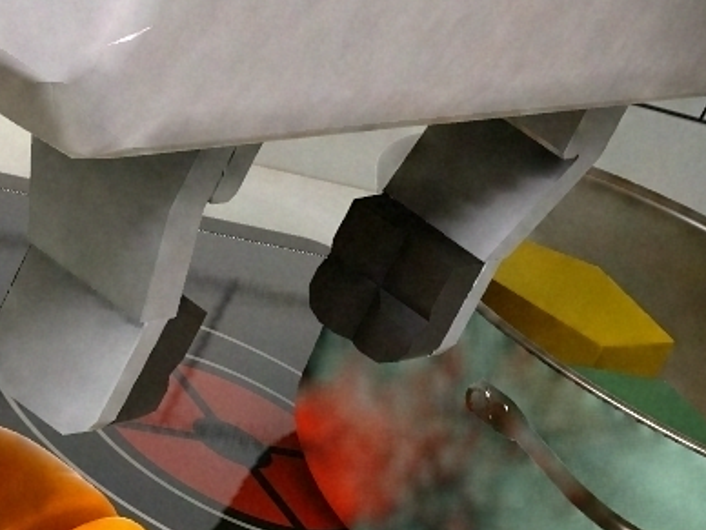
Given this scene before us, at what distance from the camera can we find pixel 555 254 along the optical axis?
0.639 m

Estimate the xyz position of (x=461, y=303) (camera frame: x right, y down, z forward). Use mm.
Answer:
(15, 5, 493)

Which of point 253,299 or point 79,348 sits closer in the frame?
point 79,348

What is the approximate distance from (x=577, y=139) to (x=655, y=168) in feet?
1.069

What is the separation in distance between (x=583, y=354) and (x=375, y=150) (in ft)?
0.551

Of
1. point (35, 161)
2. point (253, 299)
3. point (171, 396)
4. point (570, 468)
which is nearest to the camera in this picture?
point (35, 161)

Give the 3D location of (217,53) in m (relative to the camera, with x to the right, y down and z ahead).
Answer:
(-0.014, -0.022, 0.368)

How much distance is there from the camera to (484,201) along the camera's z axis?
493 millimetres

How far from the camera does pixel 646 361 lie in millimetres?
623

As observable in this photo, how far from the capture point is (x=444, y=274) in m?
0.484

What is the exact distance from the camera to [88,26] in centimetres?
35.1

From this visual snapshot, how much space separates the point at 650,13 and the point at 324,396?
15.6 cm

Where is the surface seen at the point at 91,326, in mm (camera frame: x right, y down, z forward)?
(-30, 7, 418)

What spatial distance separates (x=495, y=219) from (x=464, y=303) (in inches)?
0.48

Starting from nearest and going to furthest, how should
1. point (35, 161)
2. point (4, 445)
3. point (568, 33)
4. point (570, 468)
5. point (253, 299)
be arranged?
point (35, 161)
point (568, 33)
point (4, 445)
point (570, 468)
point (253, 299)

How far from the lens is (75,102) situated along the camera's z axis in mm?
356

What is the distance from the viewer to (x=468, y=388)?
568 mm

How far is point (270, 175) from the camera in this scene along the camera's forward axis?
75.2cm

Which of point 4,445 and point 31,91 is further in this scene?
point 4,445

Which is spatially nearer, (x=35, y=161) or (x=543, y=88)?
(x=35, y=161)

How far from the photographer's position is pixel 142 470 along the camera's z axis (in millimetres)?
584

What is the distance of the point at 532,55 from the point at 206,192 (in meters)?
0.053

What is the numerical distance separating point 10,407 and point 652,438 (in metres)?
0.104
